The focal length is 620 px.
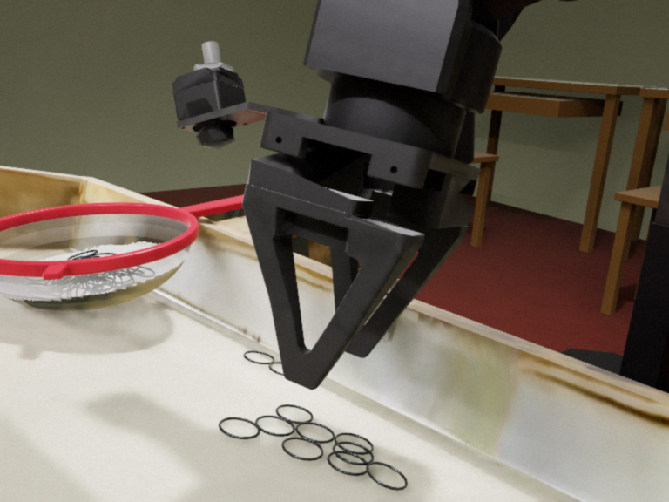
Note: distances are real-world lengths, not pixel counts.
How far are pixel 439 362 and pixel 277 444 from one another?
9.9 centimetres

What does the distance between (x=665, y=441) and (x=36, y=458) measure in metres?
0.252

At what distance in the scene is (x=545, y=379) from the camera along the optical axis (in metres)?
0.294

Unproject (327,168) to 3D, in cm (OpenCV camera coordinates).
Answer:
(-0.3, -3.4, 25.6)

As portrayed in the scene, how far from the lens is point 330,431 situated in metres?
0.298

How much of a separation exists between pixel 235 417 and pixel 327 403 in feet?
0.206

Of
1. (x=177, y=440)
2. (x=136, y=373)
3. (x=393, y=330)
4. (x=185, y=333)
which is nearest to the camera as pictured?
(x=177, y=440)

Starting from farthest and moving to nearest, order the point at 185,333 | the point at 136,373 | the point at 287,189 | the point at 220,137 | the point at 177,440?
the point at 185,333
the point at 136,373
the point at 220,137
the point at 177,440
the point at 287,189

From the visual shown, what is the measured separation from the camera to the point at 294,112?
253 millimetres

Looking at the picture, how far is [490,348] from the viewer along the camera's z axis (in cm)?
30.9

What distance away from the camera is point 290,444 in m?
0.281

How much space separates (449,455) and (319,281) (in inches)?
4.83

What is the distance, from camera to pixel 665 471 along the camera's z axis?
0.879 ft

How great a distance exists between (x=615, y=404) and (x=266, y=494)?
15.7 centimetres

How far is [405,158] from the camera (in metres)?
0.207

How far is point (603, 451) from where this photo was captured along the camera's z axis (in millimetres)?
283

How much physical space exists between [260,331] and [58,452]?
0.179m

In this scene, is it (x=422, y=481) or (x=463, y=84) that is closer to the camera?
(x=463, y=84)

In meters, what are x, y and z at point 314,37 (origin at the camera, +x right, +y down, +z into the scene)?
(-0.008, -0.079, 0.231)

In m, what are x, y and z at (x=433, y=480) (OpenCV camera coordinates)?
(0.044, 0.103, 0.279)

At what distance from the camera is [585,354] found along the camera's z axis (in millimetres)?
1235

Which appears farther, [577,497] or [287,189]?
[577,497]

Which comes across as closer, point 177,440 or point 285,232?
point 285,232
